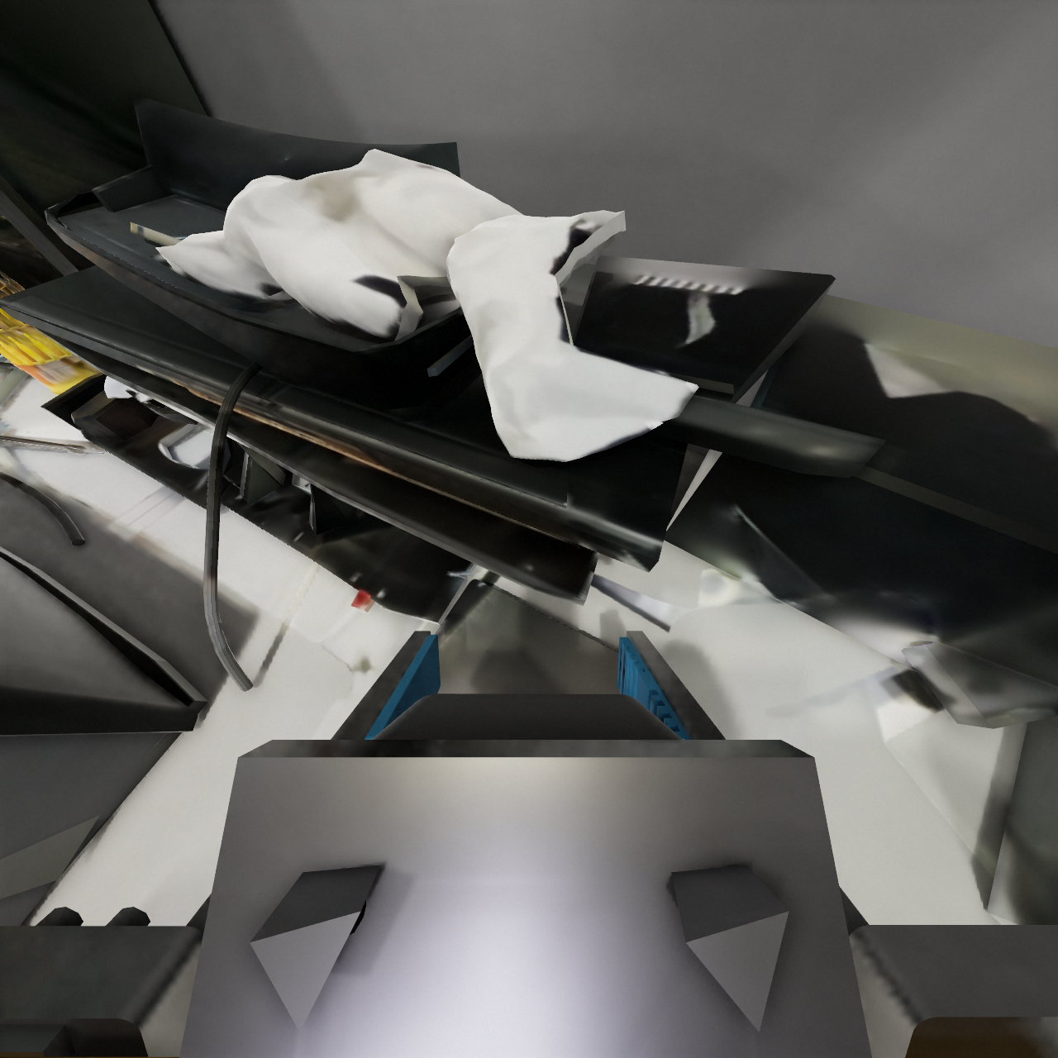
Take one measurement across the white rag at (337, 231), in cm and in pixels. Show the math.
True size ≈ 5.9 cm
Edges: (315, 317), (354, 165)
Size in pixels = sqrt((354 - 315)^2 + (317 - 165)^2) = 157 px
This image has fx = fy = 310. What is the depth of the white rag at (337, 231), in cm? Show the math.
Depth = focal length * true size / size in pixels = 310 * 5.9 / 157 = 11.6 cm
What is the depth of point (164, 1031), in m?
0.03
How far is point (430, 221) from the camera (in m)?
0.12
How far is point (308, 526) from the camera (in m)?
0.19
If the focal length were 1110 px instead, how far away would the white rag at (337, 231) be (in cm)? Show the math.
Depth = focal length * true size / size in pixels = 1110 * 5.9 / 157 = 41.7 cm
